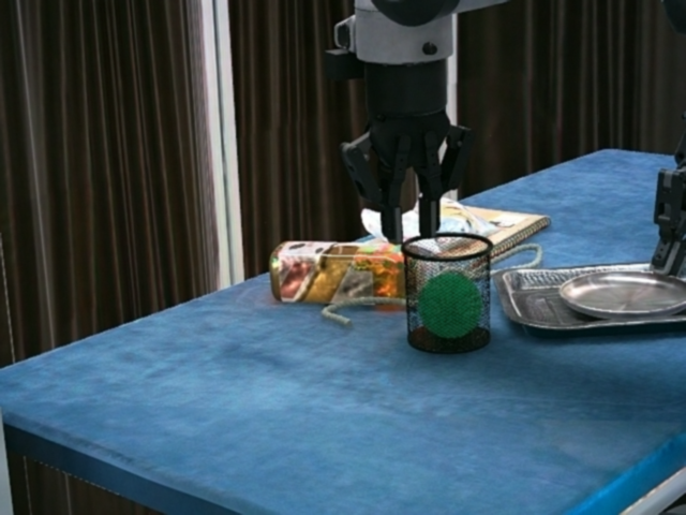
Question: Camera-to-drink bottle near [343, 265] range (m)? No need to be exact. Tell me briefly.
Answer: I'd say 1.5 m.

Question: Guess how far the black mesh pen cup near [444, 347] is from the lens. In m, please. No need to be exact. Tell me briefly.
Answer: 1.4 m or so.

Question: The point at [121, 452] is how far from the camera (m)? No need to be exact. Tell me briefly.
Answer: 1.2 m or so.

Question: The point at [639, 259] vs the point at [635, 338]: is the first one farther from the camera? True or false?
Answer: True.

